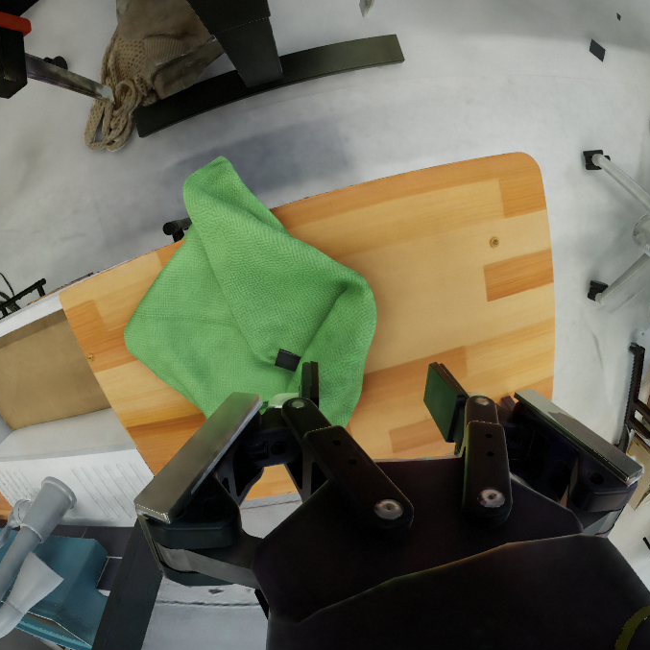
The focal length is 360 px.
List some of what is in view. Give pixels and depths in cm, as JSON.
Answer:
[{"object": "office chair", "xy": [593, 161], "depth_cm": 67.8}, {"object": "toy faucet", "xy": [28, 581], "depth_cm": 16.5}]

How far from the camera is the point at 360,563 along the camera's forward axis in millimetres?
62

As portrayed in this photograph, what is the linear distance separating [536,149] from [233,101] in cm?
73.1

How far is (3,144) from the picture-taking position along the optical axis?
2.080 feet

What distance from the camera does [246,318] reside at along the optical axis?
0.801 ft

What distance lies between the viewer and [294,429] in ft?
0.36

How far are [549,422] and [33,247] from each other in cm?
112.3

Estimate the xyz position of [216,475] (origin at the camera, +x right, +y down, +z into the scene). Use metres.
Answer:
(-0.028, 0.039, 0.084)

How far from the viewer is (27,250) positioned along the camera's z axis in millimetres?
754

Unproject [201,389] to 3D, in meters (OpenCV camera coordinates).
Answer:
(-0.092, 0.048, 0.254)

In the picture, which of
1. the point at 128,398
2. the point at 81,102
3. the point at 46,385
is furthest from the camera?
the point at 81,102

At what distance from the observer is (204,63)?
0.57 meters

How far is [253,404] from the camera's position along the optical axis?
11.4 cm

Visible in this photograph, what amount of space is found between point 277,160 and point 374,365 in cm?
61.6

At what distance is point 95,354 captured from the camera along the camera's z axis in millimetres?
261

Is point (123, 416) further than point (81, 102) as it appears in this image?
No

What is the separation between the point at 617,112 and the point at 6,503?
1636 mm

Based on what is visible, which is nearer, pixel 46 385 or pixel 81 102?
pixel 46 385
